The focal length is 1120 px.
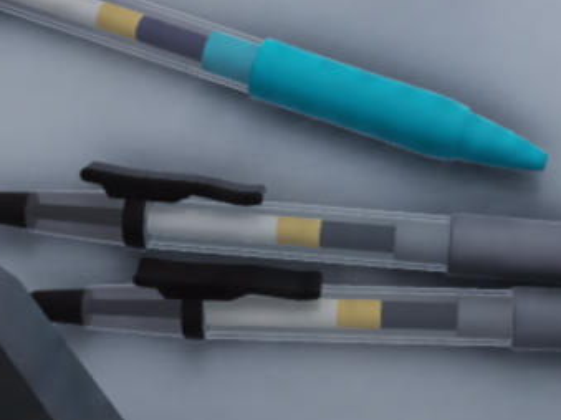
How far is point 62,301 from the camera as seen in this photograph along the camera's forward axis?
8.22 inches

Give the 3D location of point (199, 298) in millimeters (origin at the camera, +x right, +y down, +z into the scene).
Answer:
(-14, 16, 204)

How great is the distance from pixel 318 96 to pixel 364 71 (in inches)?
0.40

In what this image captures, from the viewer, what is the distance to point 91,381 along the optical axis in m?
0.119

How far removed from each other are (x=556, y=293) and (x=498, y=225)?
1.6 cm

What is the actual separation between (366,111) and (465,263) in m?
0.034

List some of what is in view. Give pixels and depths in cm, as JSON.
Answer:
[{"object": "teal pen grip", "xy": [273, 75], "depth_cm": 21.1}]

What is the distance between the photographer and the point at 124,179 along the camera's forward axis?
20.8cm

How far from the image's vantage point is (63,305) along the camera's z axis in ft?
0.685

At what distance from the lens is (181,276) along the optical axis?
0.665 ft

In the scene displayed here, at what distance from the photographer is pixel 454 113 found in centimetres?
20.6

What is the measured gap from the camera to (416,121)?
206mm

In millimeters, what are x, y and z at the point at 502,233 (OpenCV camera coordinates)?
(40, 4, 201)

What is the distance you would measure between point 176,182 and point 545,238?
0.068 m

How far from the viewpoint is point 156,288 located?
203mm
